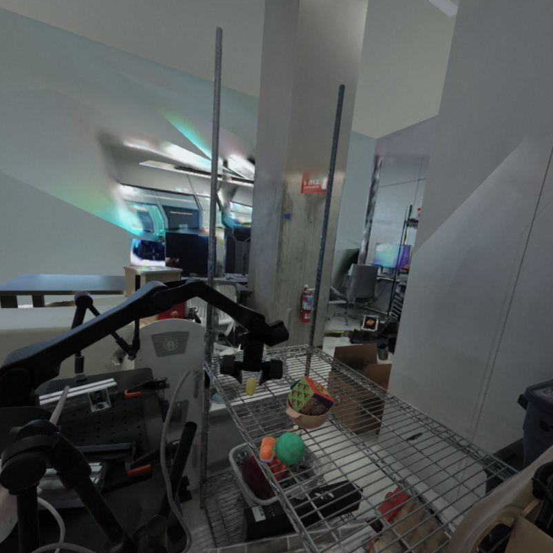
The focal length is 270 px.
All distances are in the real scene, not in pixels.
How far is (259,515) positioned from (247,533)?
0.07 m

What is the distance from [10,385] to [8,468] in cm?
30.8

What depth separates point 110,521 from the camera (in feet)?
0.89

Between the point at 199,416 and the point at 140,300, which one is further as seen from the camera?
the point at 199,416

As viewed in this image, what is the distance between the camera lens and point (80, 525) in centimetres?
36.1

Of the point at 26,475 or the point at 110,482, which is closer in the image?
the point at 26,475

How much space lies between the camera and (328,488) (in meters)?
0.99

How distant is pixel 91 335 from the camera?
1.669ft

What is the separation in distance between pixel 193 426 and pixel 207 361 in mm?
767

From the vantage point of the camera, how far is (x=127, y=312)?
0.54 meters

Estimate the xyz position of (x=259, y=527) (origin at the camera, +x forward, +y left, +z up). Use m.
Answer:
(0.852, 0.059, -0.885)

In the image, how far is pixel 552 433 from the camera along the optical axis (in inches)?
25.13

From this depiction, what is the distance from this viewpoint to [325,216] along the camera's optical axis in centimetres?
120.2

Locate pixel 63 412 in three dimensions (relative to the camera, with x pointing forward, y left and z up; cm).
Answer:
(58.3, 48.7, -31.4)

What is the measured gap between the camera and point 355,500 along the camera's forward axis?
0.99 metres

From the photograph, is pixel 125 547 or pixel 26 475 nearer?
pixel 26 475

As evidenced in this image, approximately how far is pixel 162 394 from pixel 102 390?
147mm
